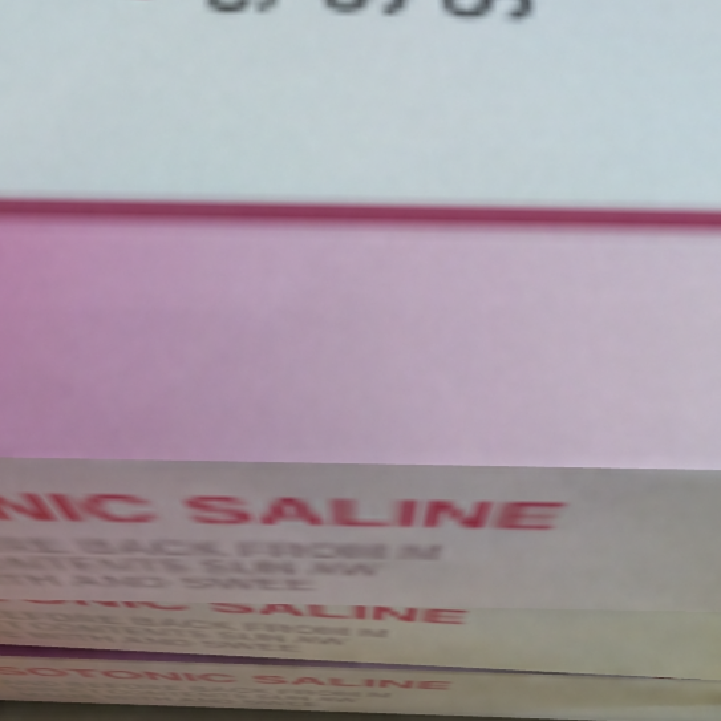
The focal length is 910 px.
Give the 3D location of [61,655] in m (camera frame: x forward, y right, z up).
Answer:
(0.082, -0.027, -0.027)

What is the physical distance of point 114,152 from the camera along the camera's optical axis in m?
0.05

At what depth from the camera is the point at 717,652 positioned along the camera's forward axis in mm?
72

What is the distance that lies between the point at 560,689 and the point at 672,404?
0.173 ft

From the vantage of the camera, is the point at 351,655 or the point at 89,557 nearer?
the point at 89,557

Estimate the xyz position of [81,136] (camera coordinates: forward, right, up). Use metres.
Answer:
(0.051, -0.015, 0.012)

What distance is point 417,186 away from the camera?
0.05 meters

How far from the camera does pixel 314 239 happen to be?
4.7 cm

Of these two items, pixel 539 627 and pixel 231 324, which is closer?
pixel 231 324

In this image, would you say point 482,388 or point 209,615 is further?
point 209,615

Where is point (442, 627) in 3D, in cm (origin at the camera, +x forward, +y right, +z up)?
(6.9, 0.6, -2.0)

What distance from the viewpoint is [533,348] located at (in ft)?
0.14

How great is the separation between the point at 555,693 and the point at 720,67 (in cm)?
6.0

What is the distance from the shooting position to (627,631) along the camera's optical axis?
6.8cm

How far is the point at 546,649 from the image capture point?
0.242 feet

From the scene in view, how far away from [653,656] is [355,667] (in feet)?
0.09

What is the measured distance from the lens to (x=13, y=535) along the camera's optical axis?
0.05 metres

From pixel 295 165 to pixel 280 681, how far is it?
56mm

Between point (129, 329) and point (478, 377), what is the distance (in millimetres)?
17

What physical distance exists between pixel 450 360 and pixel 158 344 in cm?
1.4

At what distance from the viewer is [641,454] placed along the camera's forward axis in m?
0.04
